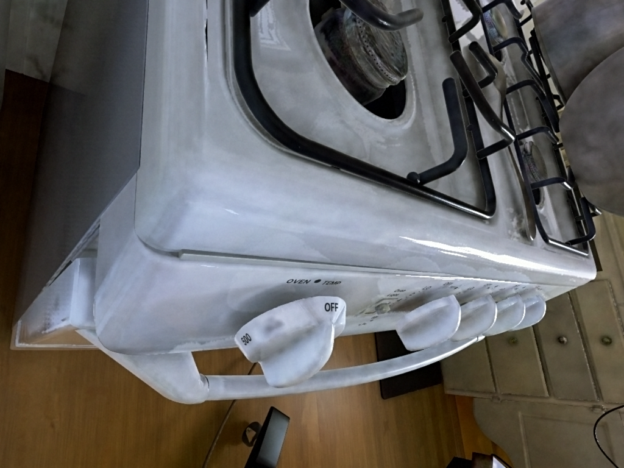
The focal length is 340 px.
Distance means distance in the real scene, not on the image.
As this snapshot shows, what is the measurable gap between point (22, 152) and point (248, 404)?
91.6 cm

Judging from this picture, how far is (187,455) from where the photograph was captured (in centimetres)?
92.3

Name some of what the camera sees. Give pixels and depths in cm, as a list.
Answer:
- knob (283, 334): 15.7 cm
- stove grate (304, 147): 13.3 cm
- drawer (559, 342): 142.8 cm
- spoon (526, 207): 29.5 cm

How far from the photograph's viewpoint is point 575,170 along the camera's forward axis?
14.71 inches

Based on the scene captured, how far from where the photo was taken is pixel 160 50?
0.12 metres

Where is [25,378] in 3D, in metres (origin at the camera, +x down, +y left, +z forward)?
(0.312, 0.620, 0.746)

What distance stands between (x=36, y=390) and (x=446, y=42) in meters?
0.99

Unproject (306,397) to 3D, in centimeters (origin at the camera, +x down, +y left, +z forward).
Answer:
(58.0, 1.8, 122.2)

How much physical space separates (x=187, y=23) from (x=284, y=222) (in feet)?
0.24

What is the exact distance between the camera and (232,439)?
1.01 meters

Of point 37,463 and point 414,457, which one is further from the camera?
point 414,457

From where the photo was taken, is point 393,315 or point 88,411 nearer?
point 393,315

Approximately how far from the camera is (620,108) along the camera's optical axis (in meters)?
0.32

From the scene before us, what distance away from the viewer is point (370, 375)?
0.34 metres

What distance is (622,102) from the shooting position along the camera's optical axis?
1.040 ft

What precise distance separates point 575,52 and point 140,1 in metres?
0.51

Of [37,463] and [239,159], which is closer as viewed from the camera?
[239,159]

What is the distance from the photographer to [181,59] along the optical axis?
0.11 meters
